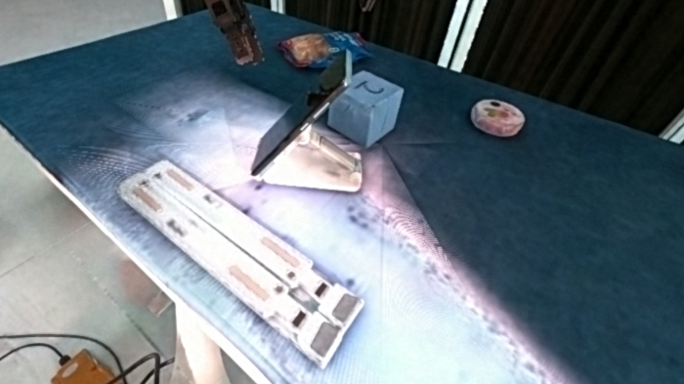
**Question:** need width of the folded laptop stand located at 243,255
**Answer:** For the folded laptop stand located at 243,255, the width is 6.2 cm.

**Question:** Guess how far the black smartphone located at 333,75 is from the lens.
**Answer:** From where the picture was taken, the black smartphone located at 333,75 is about 32.3 cm away.

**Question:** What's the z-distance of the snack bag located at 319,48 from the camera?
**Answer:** Measured from the camera, the snack bag located at 319,48 is 61.6 cm away.

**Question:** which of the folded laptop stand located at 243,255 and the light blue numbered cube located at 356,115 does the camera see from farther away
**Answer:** Between the folded laptop stand located at 243,255 and the light blue numbered cube located at 356,115, the one lying at greater depth is the light blue numbered cube.

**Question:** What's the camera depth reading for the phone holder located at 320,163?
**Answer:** The camera is separated from the phone holder located at 320,163 by 41.1 cm.

